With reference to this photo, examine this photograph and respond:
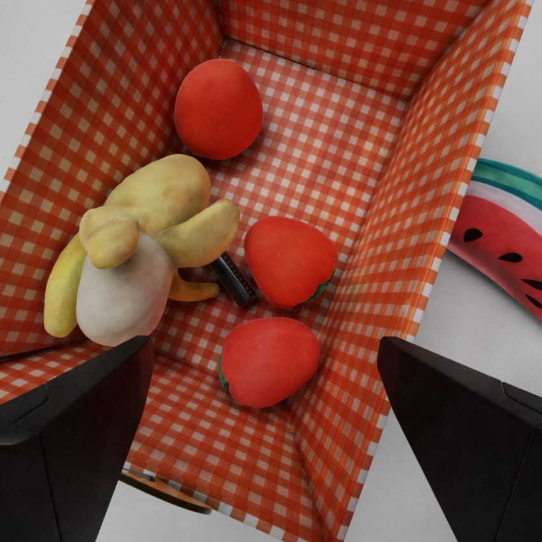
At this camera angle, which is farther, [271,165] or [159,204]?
[271,165]

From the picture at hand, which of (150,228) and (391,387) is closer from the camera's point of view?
(391,387)

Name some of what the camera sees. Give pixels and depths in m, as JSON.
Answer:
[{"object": "banana plush", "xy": [128, 253], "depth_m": 0.132}, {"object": "black bar", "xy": [227, 271], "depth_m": 0.223}, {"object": "strawberry plush", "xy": [294, 256], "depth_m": 0.187}, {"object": "small red plush", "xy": [229, 95], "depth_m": 0.196}]

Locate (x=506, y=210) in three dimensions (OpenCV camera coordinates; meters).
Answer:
(0.122, -0.031, 0.195)

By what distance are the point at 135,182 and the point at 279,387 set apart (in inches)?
4.97

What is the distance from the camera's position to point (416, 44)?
8.19 inches

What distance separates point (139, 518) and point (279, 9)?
1.063 ft

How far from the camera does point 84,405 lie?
0.210ft

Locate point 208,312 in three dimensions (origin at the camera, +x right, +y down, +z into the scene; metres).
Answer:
(-0.040, 0.026, 0.231)

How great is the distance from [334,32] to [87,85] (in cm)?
14.1

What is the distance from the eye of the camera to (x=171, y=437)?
15.8 centimetres

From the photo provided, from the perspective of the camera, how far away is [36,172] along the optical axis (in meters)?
0.16

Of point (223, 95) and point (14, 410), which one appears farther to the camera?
point (223, 95)

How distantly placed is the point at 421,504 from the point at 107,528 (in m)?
0.20

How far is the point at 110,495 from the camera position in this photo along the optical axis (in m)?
0.08

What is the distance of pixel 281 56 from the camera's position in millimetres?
243

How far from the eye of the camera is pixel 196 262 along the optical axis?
18.7cm

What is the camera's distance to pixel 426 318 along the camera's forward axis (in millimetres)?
237
